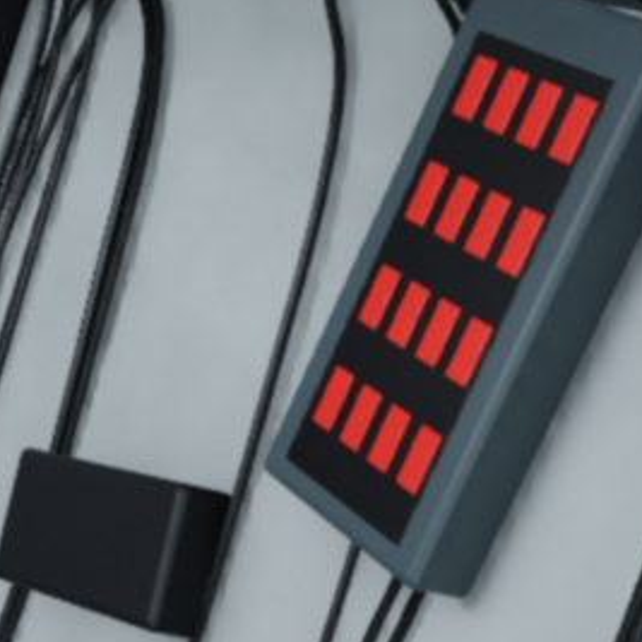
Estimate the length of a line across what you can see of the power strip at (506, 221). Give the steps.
Actual size: about 19.8 cm
Opposite edges: (353, 542), (609, 7)
Apparent size = sqrt((609 - 353)^2 + (542 - 7)^2) = 593 px
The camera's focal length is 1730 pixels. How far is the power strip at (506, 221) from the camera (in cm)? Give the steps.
Distance = focal length * actual size / apparent size = 1730 * 19.8 / 593 = 57.8 cm
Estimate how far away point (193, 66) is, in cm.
79.1
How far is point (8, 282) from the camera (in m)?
0.874
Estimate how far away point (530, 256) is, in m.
0.562
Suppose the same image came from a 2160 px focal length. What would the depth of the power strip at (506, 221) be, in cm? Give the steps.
Distance = focal length * actual size / apparent size = 2160 * 19.8 / 593 = 72.1 cm
